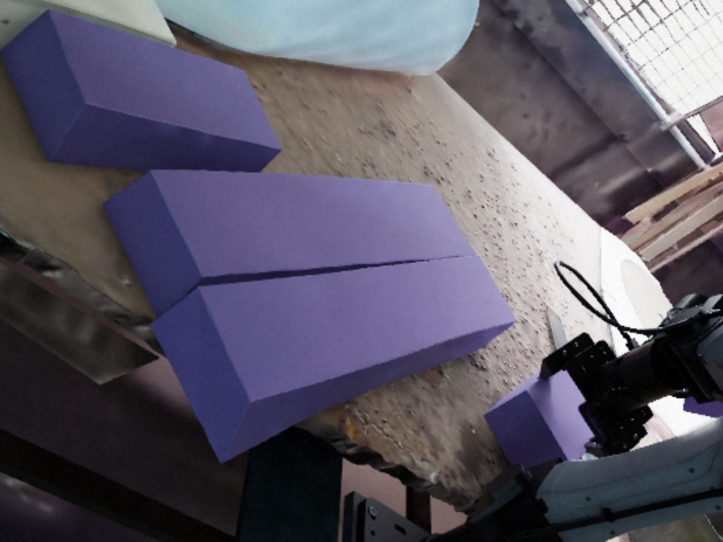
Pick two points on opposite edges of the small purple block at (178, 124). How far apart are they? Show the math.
True size ~ 25.3 cm
Endpoints: (8, 72), (276, 155)
Size in pixels = sqrt((276 - 8)**2 + (155 - 72)**2) = 281 px
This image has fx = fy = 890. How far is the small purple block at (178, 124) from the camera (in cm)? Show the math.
Distance from the camera = focal length * true size / size in pixels = 890 * 25.3 / 281 = 80.1 cm
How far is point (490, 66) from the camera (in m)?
2.121
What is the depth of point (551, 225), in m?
1.656
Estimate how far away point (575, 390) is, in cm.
109.3
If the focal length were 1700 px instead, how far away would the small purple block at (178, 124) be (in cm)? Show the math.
Distance from the camera = focal length * true size / size in pixels = 1700 * 25.3 / 281 = 153.1 cm
